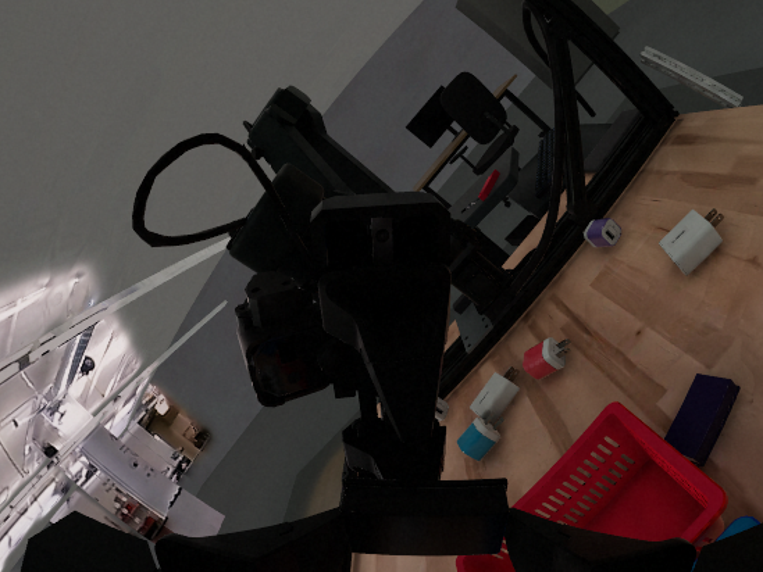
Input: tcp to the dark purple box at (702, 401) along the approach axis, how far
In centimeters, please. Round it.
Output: 8 cm
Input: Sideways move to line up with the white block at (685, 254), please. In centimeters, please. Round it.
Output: 22 cm to the right
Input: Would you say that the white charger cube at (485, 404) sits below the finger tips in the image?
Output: no
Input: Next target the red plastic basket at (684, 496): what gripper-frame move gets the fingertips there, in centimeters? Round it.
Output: 15 cm to the right, 5 cm down, 6 cm forward
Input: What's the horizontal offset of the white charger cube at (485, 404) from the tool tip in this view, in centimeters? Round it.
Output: 6 cm to the right
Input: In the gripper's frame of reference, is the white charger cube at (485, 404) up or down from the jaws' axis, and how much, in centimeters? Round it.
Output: 5 cm down
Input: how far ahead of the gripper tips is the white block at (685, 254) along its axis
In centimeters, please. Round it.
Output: 17 cm
